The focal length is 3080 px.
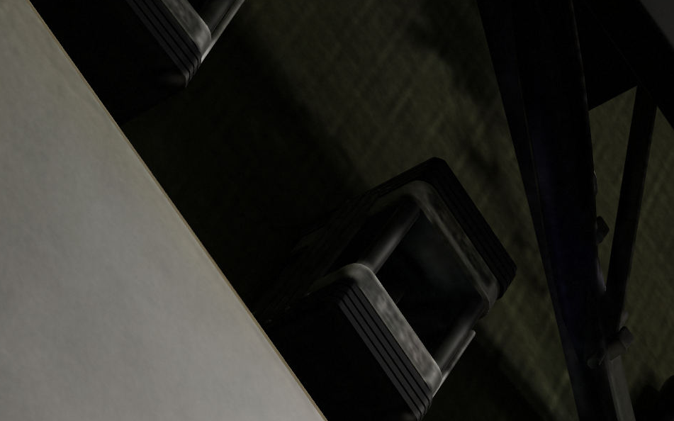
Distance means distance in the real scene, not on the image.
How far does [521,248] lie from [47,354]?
1502 millimetres

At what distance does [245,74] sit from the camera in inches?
117.62

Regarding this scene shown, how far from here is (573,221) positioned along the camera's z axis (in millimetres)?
3011

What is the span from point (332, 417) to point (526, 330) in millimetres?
567

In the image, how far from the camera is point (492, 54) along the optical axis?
299.0cm

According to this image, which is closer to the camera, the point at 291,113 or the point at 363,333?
the point at 363,333

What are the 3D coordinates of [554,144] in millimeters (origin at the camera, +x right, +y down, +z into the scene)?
(209, -64, 2962)

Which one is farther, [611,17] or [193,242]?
[611,17]

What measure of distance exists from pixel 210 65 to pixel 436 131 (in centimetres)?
37.5

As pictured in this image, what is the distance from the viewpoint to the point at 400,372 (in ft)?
8.752

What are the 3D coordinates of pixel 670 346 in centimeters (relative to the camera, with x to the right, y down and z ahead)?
(37.4, 15.3, 345.4)

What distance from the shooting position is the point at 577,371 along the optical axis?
3.104 metres

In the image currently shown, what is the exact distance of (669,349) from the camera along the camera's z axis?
3448 mm

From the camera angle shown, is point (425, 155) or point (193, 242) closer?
point (193, 242)

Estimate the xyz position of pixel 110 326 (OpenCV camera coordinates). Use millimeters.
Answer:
(-138, 71, 1882)

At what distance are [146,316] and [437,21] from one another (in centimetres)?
146.8

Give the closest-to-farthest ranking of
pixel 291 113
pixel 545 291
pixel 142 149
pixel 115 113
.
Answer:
pixel 115 113, pixel 142 149, pixel 291 113, pixel 545 291

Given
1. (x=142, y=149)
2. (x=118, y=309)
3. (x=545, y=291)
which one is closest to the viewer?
(x=118, y=309)

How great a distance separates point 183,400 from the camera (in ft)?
6.265

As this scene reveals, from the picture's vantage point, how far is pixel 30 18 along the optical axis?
1950mm

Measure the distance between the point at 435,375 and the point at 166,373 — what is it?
0.826 m

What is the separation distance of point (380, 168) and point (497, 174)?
0.745ft

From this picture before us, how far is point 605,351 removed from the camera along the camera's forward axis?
3.086m
